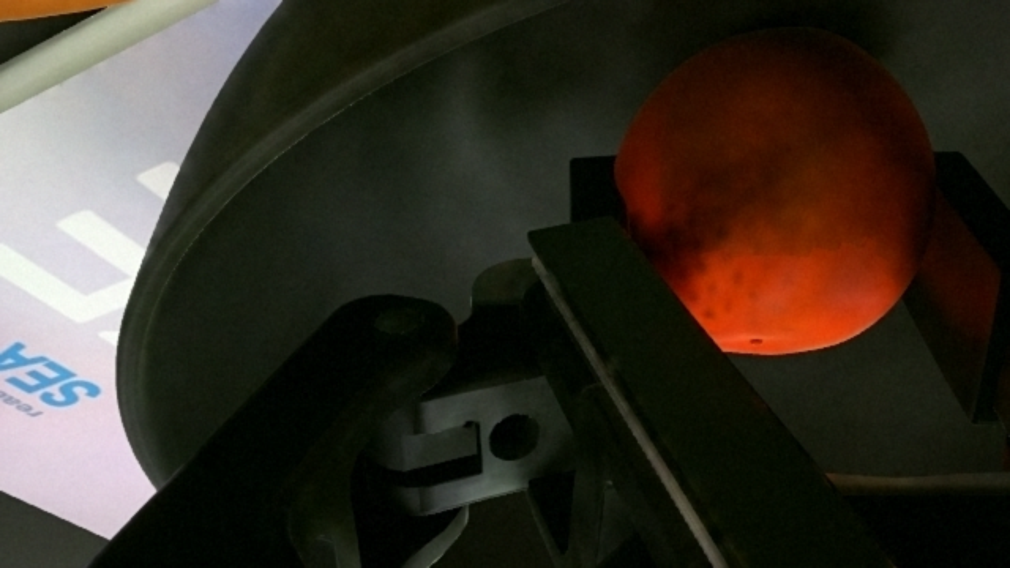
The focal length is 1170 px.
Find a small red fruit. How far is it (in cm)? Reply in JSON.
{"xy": [838, 221], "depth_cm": 13.7}
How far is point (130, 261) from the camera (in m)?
0.218
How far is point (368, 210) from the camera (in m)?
0.185
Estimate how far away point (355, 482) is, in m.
0.130
